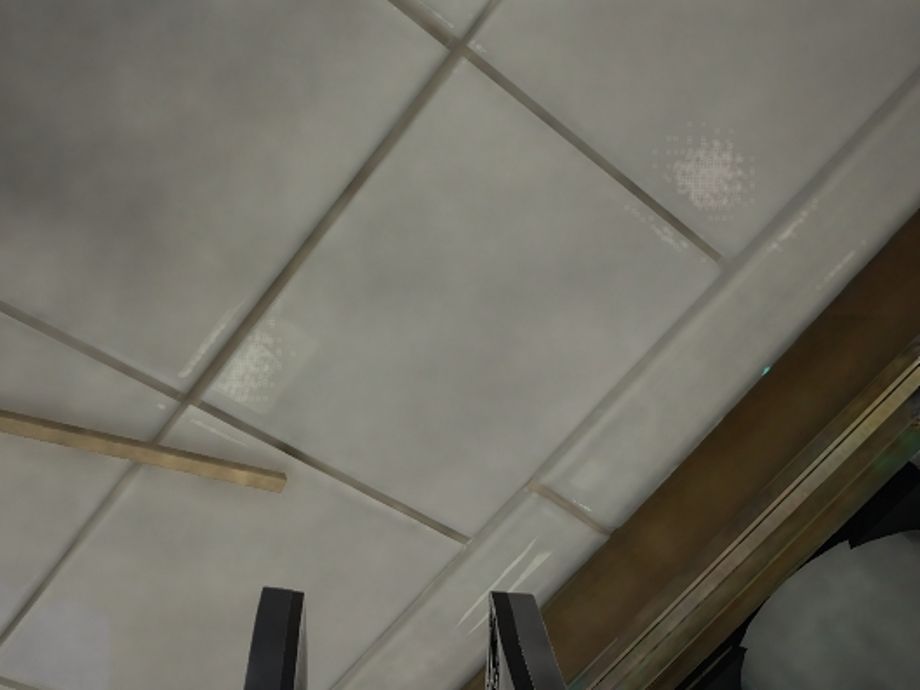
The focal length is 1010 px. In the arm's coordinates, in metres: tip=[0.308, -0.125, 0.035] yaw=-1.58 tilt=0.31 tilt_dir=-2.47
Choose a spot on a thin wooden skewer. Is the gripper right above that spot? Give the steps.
Thin wooden skewer: at (7, 417)
Spot straight below the gripper: (289, 294)
Error right in the image ≈ -0.072 m
Error up in the image ≈ -0.025 m
Image right, in the arm's axes = (cos(yaw), sin(yaw)) = (cos(-1.58), sin(-1.58)) = (-0.009, -1.000)
Image up, in the arm's axes = (-sin(yaw), cos(yaw)) = (1.000, -0.009)
Move = error right × image right + error up × image up = -0.072 × (-0.009, -1.000) + (-0.025) × (1.000, -0.009) = (-0.024, 0.072) m
Goal = tip + move = (0.308, -0.125) + (-0.024, 0.072) = (0.284, -0.053) m
Distance to move = √((-0.024)² + 0.072²) = 0.076 m
Lined up (within 0.02 m)? 0.076 ≥ 0.02, so no
